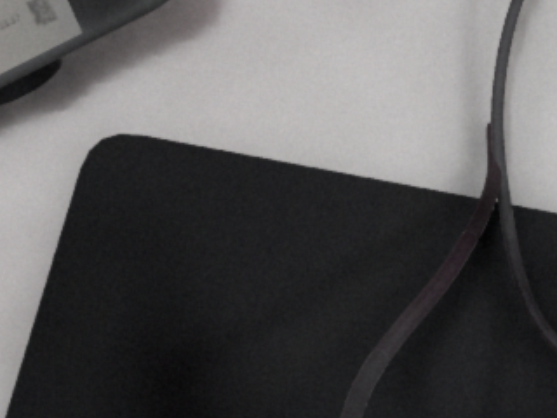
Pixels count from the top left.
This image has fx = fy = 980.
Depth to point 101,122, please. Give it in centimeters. ~21.9 centimeters.
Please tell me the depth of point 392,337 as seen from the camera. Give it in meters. ~0.172 meters.
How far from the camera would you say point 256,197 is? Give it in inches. ~8.3 inches.
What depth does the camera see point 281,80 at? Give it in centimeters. ~22.7 centimeters.
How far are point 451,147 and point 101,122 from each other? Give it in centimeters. ~7.9 centimeters.
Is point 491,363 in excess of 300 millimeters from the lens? Nope.
